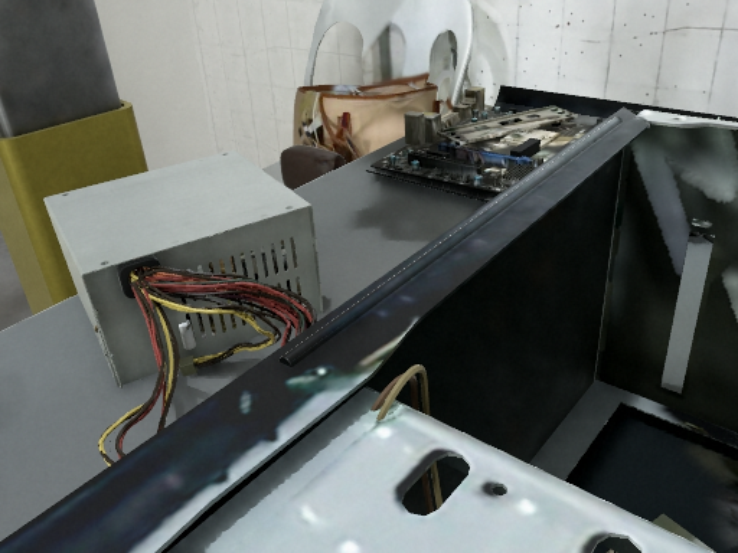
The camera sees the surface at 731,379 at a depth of 34.3 centimetres.
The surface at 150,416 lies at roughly 41.4 centimetres from the camera.
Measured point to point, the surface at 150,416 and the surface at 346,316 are 27.7 centimetres apart.
